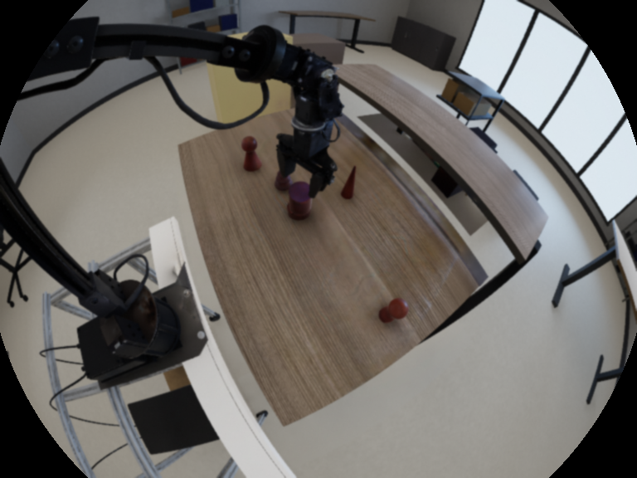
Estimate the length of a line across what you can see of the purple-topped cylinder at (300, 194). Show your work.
Real span ≈ 5.4 cm
Edges: (300, 181), (300, 215)
Span in pixels = 215 − 181 = 34 px
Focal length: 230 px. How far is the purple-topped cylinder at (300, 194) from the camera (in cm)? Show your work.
Depth = focal length × real span / span in pixels = 230 × 5.4 / 34 = 36.5 cm
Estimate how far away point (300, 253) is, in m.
0.359
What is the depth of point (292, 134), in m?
0.509
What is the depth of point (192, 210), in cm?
38.0
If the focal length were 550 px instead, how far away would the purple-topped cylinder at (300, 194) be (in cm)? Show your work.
Depth = focal length × real span / span in pixels = 550 × 5.4 / 34 = 87.4 cm
